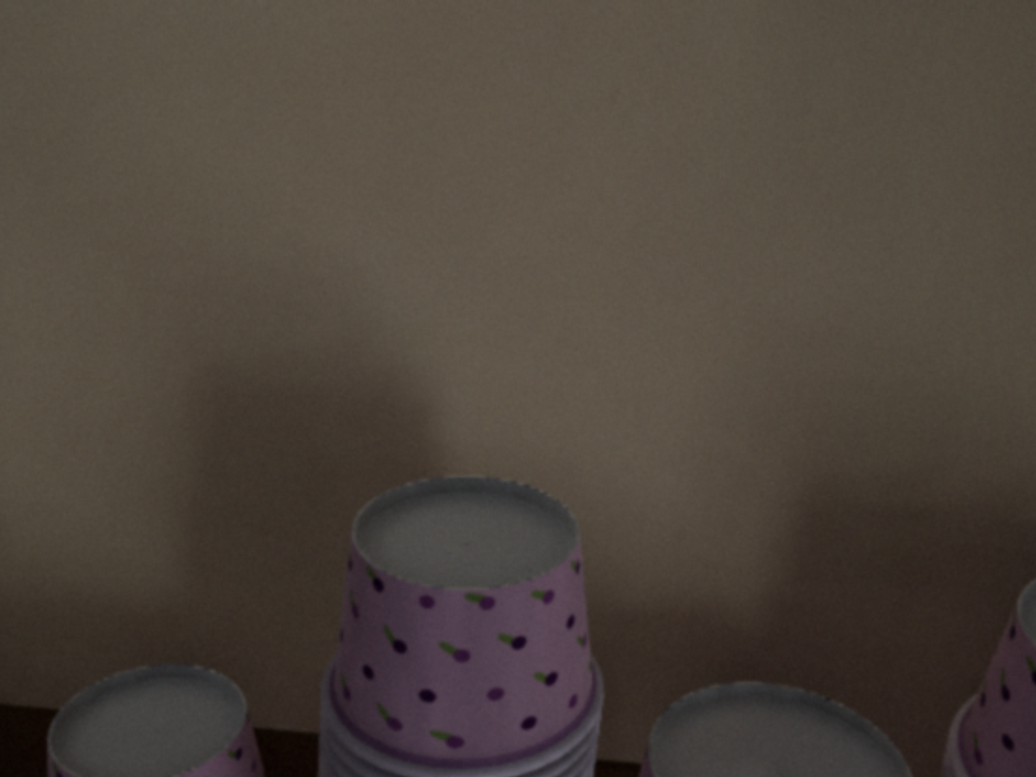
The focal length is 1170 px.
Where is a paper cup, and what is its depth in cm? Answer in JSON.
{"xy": [433, 643], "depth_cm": 35.4}
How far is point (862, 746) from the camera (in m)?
0.445
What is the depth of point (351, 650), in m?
0.375
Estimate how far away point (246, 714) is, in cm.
46.4
